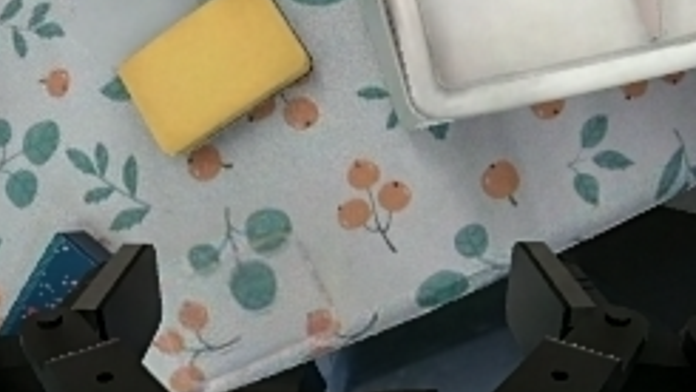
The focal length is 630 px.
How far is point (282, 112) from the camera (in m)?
0.413
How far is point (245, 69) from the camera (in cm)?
38.2
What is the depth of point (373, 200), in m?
0.413
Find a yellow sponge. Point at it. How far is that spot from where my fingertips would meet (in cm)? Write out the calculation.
Where the fingertips would meet: pixel (333, 270), depth: about 15.4 cm
Yellow sponge: pixel (208, 55), depth: about 38.3 cm
Forward = object depth - fingertip depth = 38.3 - 15.4 = 22.9 cm
Right of the fingertips: about -8.1 cm
Down from the fingertips: about -10.3 cm
Total distance = sqrt(forward^2 + right^2 + down^2) = sqrt(22.9^2 + (-8.1)^2 + (-10.3)^2) = 26.4 cm
